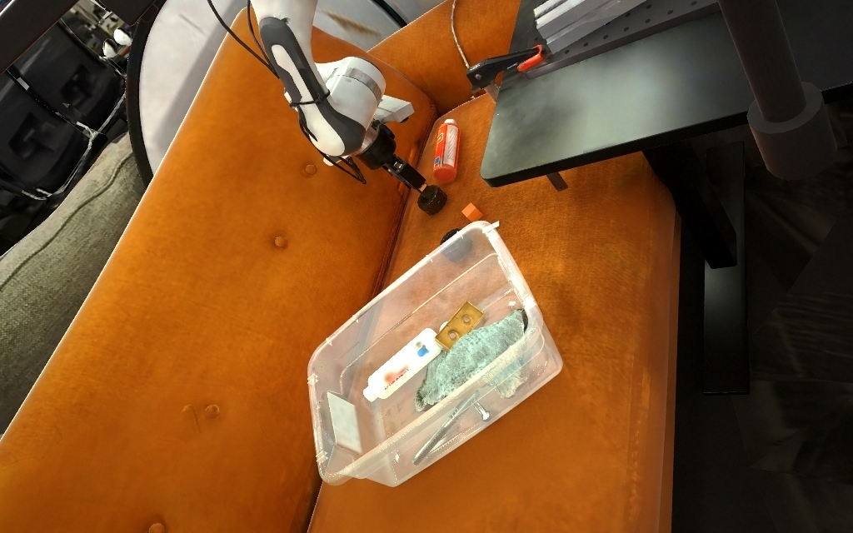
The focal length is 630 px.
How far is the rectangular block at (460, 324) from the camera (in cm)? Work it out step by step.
True size ~ 9.0 cm
Edges: (442, 346), (476, 307)
Size in pixels = sqrt((476 - 442)**2 + (346 - 307)**2) = 52 px
Depth = focal length * true size / size in pixels = 630 * 9.0 / 52 = 109.0 cm
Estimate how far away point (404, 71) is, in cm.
154.0
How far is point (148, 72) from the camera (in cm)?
136.7
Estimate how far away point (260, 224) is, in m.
1.22
